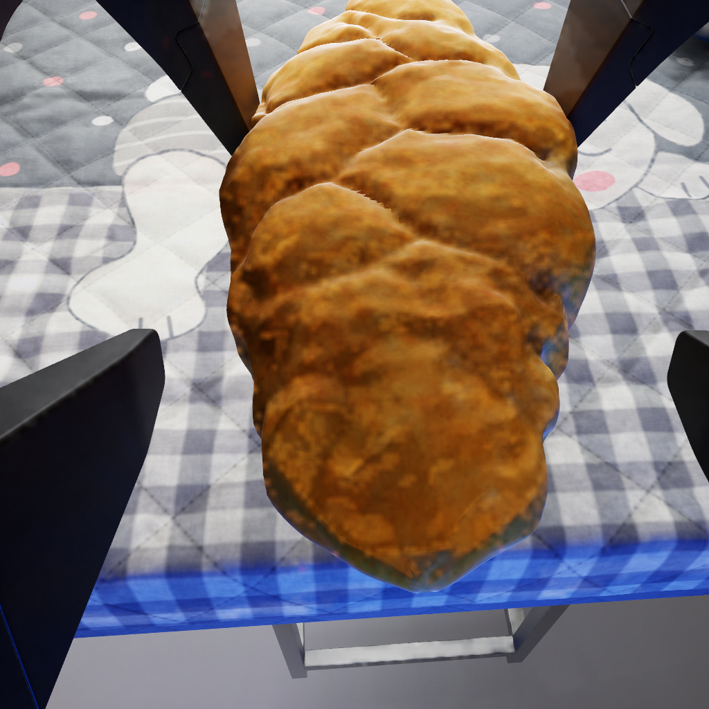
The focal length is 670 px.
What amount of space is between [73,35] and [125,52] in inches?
1.44

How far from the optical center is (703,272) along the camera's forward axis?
0.840 ft

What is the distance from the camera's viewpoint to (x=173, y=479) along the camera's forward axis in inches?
8.02

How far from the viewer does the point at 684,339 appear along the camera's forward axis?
0.108 metres

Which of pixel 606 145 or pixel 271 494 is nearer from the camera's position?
pixel 271 494

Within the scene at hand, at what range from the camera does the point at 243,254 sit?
0.441ft

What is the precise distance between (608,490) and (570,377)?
0.136ft

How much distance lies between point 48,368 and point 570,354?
0.183m

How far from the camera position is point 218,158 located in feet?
0.979

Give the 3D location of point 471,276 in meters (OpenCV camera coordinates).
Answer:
(0.021, -0.014, 0.116)

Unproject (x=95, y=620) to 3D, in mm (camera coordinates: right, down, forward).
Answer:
(-81, 84, 209)

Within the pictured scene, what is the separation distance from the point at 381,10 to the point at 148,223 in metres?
0.133

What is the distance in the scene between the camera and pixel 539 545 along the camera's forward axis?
0.192 meters

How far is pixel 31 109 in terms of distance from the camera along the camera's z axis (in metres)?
0.318

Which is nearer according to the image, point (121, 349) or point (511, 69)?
point (121, 349)

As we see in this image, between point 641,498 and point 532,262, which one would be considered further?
point 641,498

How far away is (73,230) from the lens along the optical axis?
0.270m
